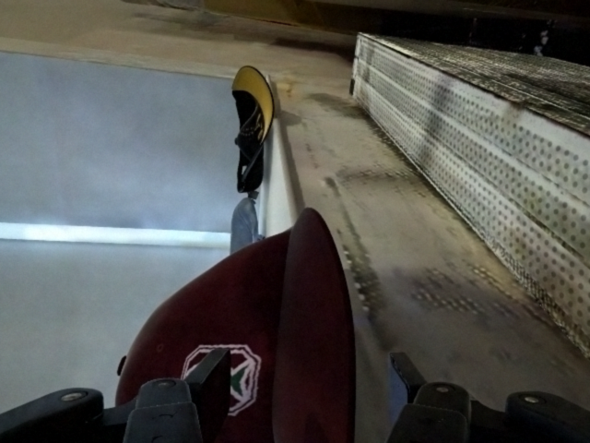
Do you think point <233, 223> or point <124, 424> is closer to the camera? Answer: Point <124, 424> sits closer.
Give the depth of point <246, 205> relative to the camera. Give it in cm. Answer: About 71.2 centimeters.
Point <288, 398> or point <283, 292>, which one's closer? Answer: Point <288, 398>.
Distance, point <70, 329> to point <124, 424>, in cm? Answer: The distance is about 77.6 centimeters.
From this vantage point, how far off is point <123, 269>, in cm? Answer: Depth: 93.7 centimeters.
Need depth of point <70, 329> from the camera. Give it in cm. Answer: I'd estimate 74.8 centimeters.
